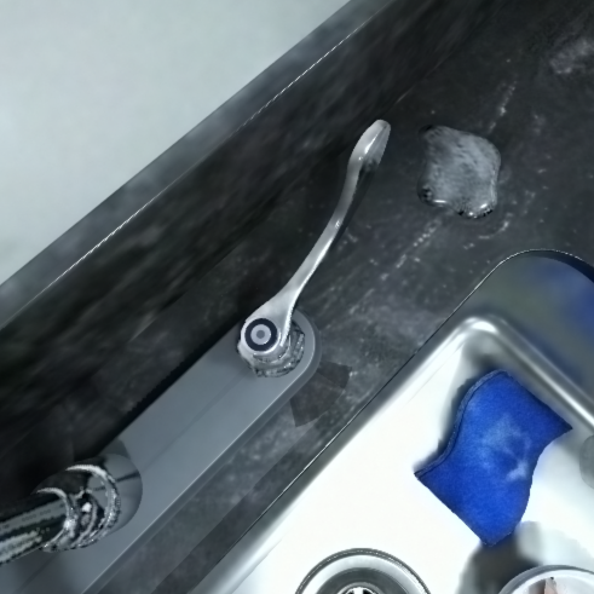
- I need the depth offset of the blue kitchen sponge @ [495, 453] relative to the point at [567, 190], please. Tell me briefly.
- The gap is 9.5 cm.
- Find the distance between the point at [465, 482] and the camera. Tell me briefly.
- The point at [465, 482] sits about 38.1 cm away.
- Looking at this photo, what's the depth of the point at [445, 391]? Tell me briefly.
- Somewhere near 41.3 cm.
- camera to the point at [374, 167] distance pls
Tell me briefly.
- That's 21.4 cm.
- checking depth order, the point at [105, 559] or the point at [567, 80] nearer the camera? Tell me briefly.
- It's the point at [105, 559].
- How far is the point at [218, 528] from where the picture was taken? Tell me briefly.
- About 26.9 cm.
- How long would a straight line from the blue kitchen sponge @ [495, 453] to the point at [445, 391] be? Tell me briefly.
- About 5.8 cm apart.
